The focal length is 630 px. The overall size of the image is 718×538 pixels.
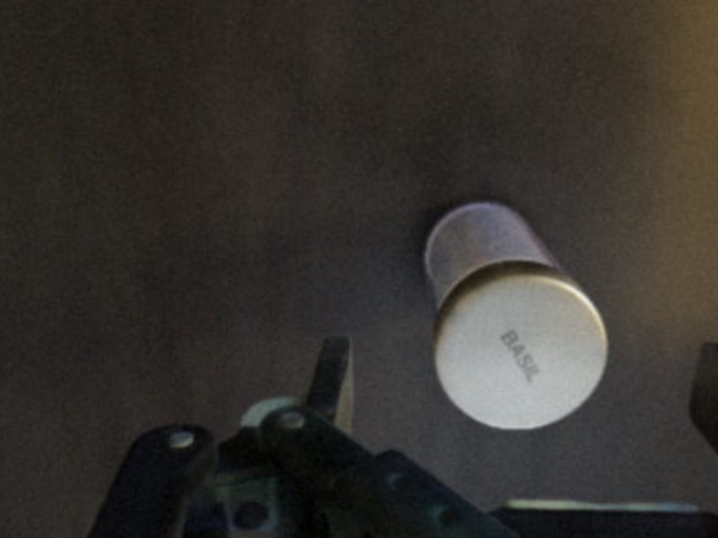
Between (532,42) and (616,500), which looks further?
(616,500)

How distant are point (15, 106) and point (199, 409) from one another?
0.140m

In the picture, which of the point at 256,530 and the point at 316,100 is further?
the point at 316,100

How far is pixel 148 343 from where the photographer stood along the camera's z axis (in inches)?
10.60

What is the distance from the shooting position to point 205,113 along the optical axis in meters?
0.237

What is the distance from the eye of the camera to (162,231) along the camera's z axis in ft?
0.830

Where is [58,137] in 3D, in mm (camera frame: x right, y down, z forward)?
(-114, -50, 243)

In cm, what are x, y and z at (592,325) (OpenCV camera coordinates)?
(5.9, 1.4, 15.8)

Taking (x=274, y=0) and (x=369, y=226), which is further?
(x=369, y=226)

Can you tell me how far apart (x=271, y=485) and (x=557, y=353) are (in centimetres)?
8.6

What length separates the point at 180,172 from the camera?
0.803ft

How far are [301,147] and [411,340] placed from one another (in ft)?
0.297

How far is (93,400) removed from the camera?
28.0 cm

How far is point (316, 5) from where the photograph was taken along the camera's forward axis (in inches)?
8.77

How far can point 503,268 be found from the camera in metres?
0.162

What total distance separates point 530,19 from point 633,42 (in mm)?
38

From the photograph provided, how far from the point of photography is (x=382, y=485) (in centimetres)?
8.9
